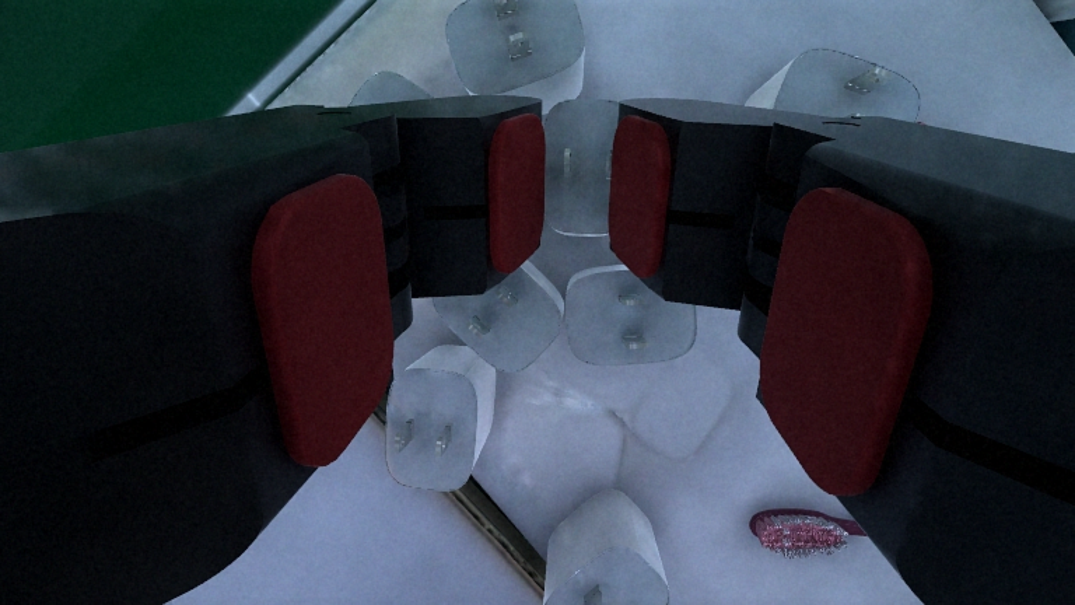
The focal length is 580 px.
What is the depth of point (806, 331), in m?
0.073
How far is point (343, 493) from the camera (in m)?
0.239
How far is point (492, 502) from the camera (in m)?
0.252
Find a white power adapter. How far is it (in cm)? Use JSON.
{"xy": [420, 408], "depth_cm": 18.9}
